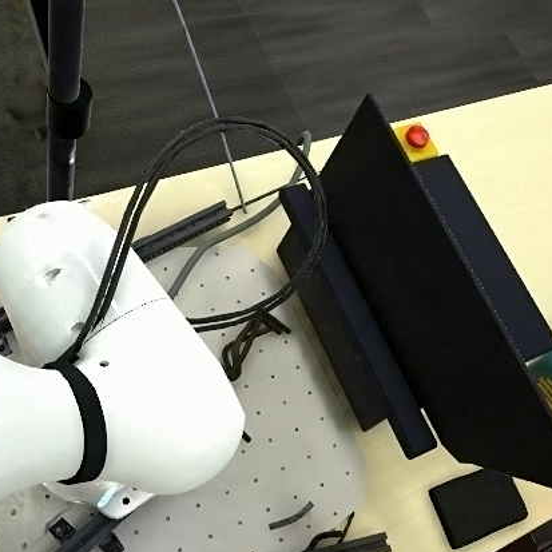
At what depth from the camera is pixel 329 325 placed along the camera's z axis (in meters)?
1.00

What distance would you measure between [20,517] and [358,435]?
445mm

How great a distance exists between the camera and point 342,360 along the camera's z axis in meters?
0.99

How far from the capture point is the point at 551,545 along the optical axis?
1.89m

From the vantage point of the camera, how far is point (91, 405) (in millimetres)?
471

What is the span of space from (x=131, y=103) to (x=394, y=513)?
5.418ft

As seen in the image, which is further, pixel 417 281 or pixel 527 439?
pixel 417 281

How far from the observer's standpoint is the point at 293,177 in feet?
3.75

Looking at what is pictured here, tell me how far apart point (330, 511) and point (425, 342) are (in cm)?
27.2

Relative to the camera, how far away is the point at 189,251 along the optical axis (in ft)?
3.40

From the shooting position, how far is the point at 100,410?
475mm

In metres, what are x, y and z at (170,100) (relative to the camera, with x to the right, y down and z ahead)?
(-0.335, -0.555, 2.289)

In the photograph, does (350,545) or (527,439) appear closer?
(527,439)

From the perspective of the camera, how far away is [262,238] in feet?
3.58

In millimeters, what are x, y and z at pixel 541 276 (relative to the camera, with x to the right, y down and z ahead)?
(449, 0, 1214)

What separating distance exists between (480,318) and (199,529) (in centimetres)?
42.8

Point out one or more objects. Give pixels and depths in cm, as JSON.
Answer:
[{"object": "laptop", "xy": [447, 261], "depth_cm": 74.8}, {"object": "flat black square", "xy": [456, 505], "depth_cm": 97.0}]

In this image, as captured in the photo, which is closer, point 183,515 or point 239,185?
point 183,515
